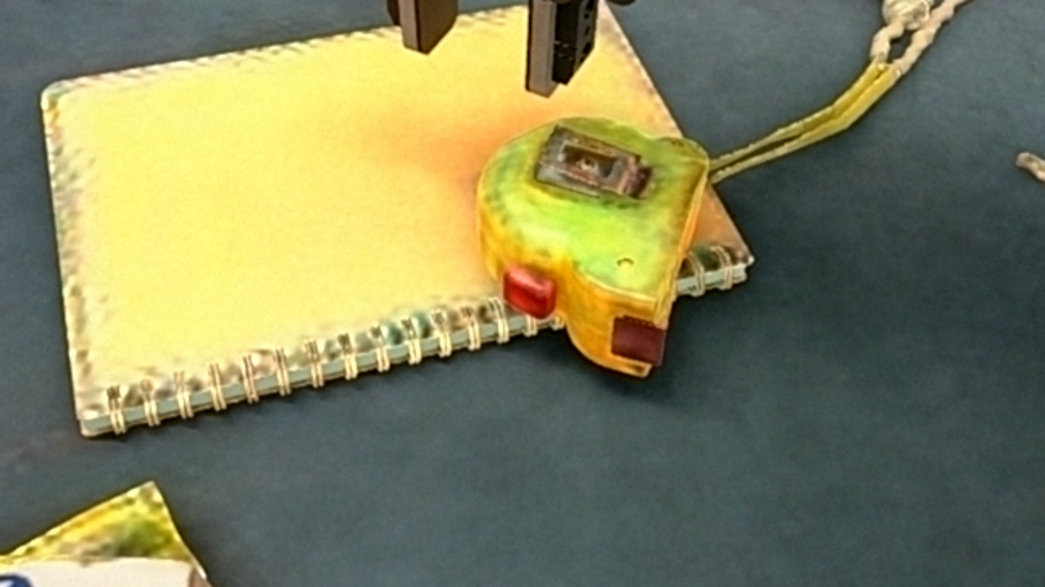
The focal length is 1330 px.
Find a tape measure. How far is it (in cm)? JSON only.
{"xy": [600, 253], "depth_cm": 37.6}
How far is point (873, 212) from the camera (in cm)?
45.9
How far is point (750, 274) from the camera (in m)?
0.434
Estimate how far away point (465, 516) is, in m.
0.365
